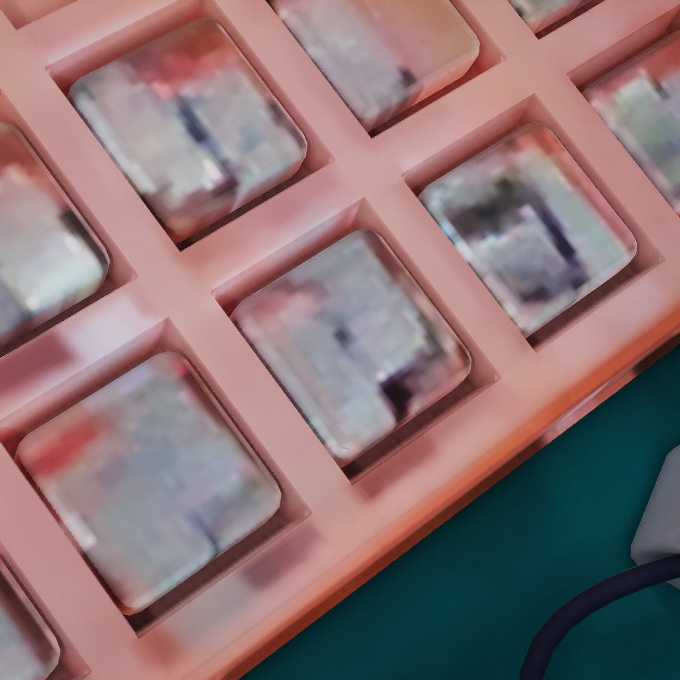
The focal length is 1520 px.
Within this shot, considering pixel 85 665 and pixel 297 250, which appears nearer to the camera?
pixel 85 665

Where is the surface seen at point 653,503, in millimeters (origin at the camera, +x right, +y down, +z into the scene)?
(88, 46, 429)

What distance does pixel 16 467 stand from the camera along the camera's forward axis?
0.36 meters

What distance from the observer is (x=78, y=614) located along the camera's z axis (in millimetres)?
355

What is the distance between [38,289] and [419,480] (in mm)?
108

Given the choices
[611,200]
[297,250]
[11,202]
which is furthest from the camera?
[611,200]

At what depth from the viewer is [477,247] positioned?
0.42 metres

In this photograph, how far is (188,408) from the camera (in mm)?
381

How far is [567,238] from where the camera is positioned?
43.2 cm

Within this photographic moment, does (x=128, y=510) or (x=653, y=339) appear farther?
(x=653, y=339)

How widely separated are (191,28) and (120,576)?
155 mm

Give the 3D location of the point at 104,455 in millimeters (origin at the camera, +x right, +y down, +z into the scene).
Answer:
(-57, 28, 371)

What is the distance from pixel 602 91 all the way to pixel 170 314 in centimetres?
15.4

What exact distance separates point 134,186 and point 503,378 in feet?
0.36

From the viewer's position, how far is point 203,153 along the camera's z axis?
16.07 inches

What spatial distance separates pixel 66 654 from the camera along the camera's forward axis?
14.09 inches

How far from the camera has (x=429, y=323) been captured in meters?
0.41

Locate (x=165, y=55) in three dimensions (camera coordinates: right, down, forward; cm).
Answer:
(-4.8, -7.8, 41.5)

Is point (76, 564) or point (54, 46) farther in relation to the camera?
point (54, 46)

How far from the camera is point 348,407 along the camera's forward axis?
394mm

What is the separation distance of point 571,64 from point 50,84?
15.5cm

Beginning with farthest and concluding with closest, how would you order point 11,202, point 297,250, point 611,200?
point 611,200, point 297,250, point 11,202
